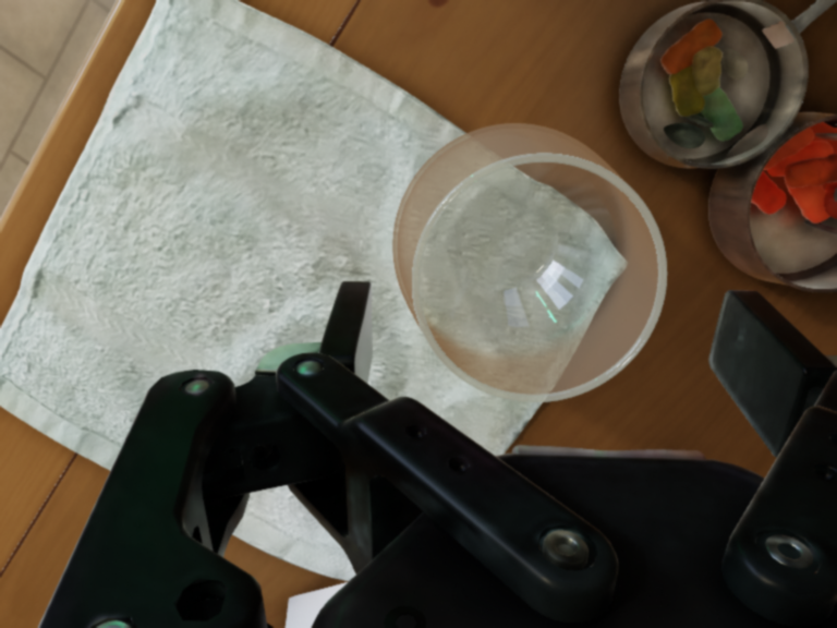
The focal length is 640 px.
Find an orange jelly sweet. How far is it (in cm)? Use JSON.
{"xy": [705, 35], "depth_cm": 25.0}
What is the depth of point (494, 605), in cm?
7.4
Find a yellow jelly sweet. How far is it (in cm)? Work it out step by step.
Location: (704, 81)
Edge pixels: (707, 47), (707, 94)
Apparent size = 94 − 47 = 47 px
Actual size ≈ 1.8 cm
Distance = focal length × actual size ÷ apparent size = 640 × 1.8 ÷ 47 = 24.5 cm
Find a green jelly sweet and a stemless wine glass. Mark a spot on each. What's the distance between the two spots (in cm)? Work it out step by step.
Green jelly sweet: pixel (725, 129), depth ≈ 26.0 cm
Stemless wine glass: pixel (495, 224), depth ≈ 27.2 cm
Gap in the image plane ≈ 10.0 cm
Depth gap = 27.2 − 26.0 = 1.2 cm
Straight-line distance = √(gap in the image plane² + depth gap²) = √(10.0² + 1.2²) = 10.1 cm
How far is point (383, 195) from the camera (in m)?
0.280
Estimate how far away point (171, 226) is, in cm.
28.2
